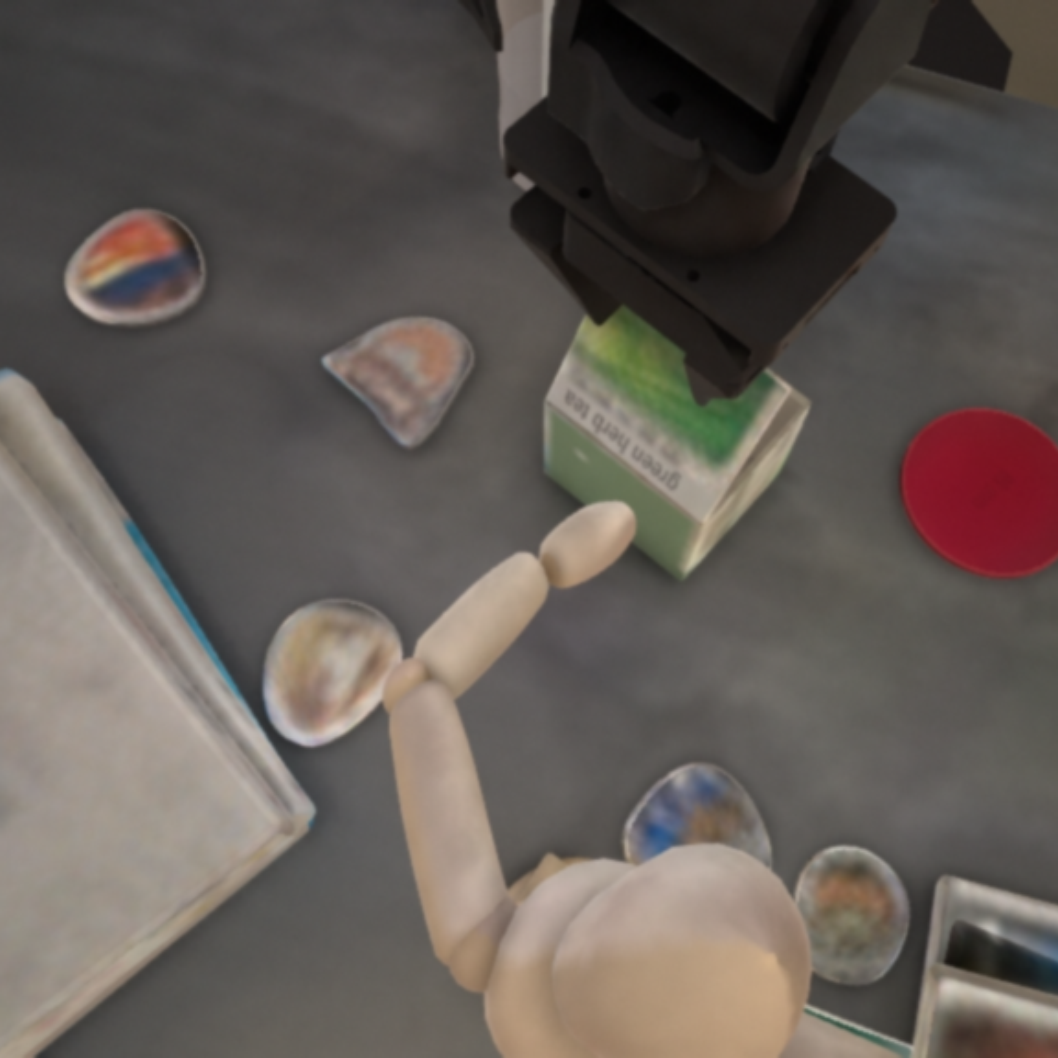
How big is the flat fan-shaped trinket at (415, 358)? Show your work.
True span ≈ 5.8 cm
Edges: (367, 405), (450, 325)
Span in pixels = √((450 − 367)² + (405 − 325)²) = 115 px
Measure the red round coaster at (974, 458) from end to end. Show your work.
True span ≈ 8.8 cm
Edges: (924, 427), (1055, 559)
Span in pixels = √((1055 − 924)² + (559 − 427)²) = 186 px
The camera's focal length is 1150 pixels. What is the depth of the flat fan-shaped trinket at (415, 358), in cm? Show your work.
Distance = focal length × true span / span in pixels = 1150 × 5.8 / 115 = 58.0 cm
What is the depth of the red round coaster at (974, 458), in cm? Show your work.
Distance = focal length × true span / span in pixels = 1150 × 8.8 / 186 = 54.4 cm
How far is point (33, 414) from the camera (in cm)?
48.0
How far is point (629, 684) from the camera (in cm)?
51.1
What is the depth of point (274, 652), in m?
0.500
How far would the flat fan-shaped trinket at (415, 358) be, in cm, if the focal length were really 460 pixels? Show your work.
Distance = focal length × true span / span in pixels = 460 × 5.8 / 115 = 23.2 cm
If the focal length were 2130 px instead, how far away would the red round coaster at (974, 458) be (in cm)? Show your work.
Distance = focal length × true span / span in pixels = 2130 × 8.8 / 186 = 100.8 cm
